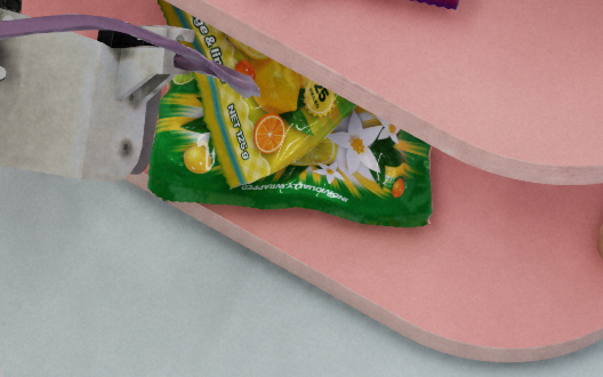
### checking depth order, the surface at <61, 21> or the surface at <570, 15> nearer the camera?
the surface at <61, 21>

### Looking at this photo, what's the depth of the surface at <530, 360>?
about 1149 millimetres

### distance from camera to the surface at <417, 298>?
about 1146 millimetres

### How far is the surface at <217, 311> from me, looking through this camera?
about 1167 millimetres

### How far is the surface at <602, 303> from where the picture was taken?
about 1153 millimetres

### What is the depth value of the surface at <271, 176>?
about 1156 millimetres

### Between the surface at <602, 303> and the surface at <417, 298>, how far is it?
about 87 millimetres

